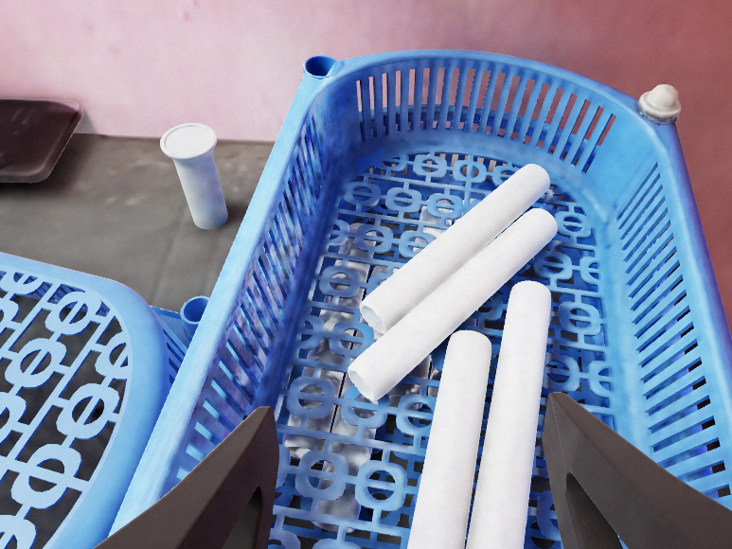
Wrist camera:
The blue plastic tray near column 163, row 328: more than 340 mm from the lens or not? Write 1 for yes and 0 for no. 0
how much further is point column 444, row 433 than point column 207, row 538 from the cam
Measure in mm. 146 mm.
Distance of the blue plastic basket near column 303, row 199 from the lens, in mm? 286 mm.
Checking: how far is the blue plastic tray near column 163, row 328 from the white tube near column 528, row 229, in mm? 188 mm.
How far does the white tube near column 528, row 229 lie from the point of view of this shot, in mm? 283 mm.
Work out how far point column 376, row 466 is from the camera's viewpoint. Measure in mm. 237 mm.
